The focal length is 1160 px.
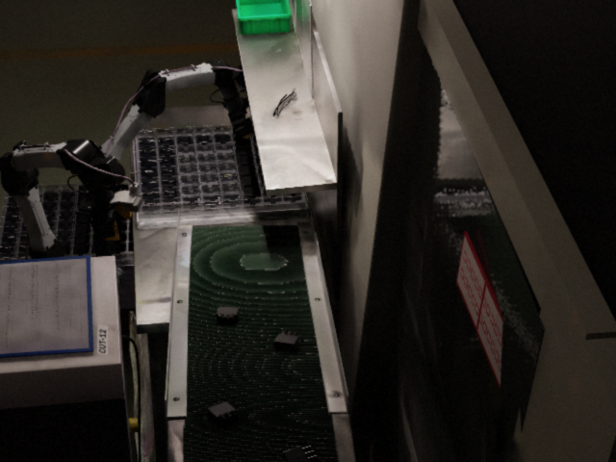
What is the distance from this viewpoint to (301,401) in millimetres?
2513

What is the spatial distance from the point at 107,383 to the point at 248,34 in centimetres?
169.1

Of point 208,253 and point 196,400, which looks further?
point 208,253

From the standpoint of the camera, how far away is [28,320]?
2.55m

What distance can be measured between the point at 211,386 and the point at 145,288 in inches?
37.40

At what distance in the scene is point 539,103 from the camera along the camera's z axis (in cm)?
214.9

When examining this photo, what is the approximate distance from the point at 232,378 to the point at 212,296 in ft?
1.35

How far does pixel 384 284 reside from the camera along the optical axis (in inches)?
118.78

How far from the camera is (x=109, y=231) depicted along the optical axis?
3.13 m

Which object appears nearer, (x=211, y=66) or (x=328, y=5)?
(x=328, y=5)

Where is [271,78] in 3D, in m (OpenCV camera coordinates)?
(-0.113, -0.477, 3.632)

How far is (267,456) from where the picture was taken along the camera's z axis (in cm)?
236.9

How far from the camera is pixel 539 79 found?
2.22 m

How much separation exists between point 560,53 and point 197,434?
1.07 meters

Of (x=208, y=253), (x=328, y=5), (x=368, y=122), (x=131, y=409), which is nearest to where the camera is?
(x=368, y=122)

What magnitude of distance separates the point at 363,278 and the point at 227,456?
2.759ft

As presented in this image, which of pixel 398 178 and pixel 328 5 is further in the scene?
pixel 328 5

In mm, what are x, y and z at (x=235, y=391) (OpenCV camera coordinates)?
(-159, 352, 2550)

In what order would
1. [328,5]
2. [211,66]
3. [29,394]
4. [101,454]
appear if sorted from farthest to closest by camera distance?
1. [211,66]
2. [328,5]
3. [101,454]
4. [29,394]

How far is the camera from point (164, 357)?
171.94 inches

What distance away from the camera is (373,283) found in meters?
3.01

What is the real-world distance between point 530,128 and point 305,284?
1101mm

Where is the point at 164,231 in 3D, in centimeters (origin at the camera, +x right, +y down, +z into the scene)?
(-45.6, 0.2, 368.2)
